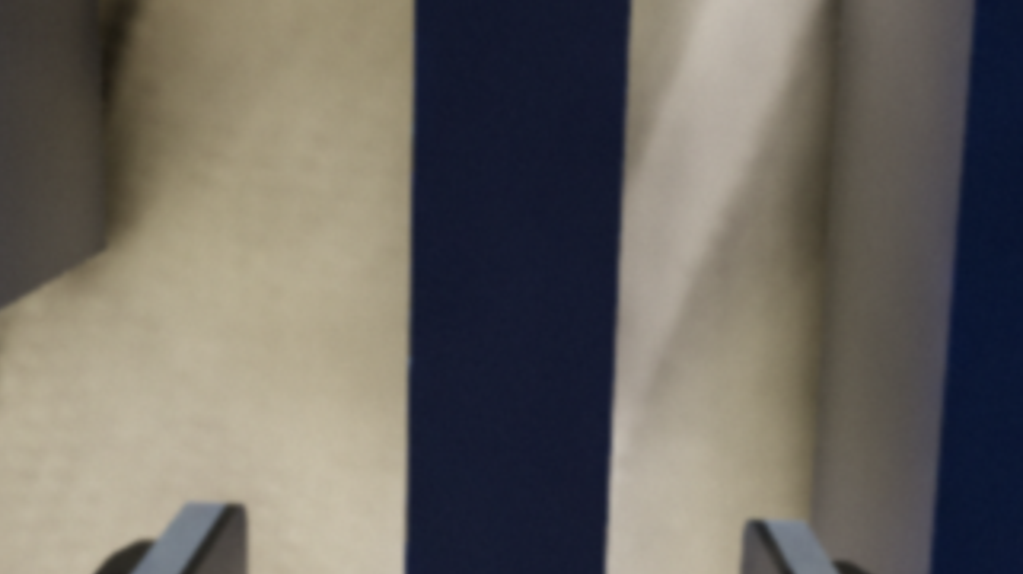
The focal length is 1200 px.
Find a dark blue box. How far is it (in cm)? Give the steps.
Position in the image: (530, 441)
Opposite edges: (411, 122), (624, 130)
Size in pixels = √((624 − 411)² + (130 − 122)²) = 213 px
Real size ≈ 3.4 cm
Depth = focal length × real size / size in pixels = 1200 × 3.4 / 213 = 19.2 cm
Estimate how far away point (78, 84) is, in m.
0.250
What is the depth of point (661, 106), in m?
0.269
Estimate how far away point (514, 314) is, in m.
0.197
